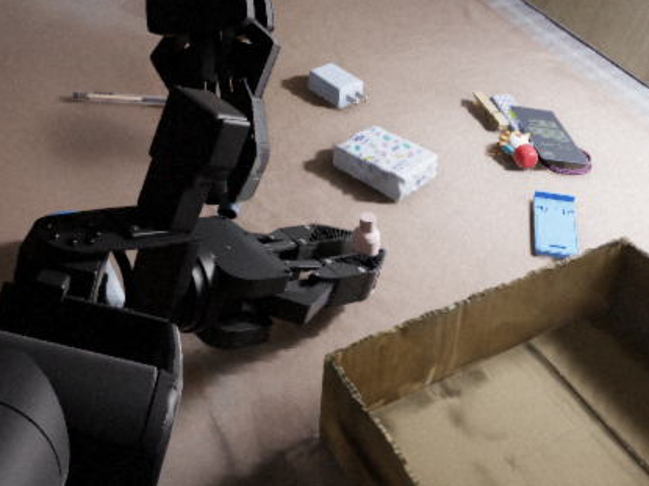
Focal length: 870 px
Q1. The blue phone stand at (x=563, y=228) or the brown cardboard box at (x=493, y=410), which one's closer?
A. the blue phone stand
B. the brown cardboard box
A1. B

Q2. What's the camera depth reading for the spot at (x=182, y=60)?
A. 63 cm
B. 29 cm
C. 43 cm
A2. A

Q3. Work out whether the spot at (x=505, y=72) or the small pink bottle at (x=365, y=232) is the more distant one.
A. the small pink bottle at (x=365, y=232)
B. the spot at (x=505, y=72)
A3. B

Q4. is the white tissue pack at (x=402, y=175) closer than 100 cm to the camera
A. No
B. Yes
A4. B

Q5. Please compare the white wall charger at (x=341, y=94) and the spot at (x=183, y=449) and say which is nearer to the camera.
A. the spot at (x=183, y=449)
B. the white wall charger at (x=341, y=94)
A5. A

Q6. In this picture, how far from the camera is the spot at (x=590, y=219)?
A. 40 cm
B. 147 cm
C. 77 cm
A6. C

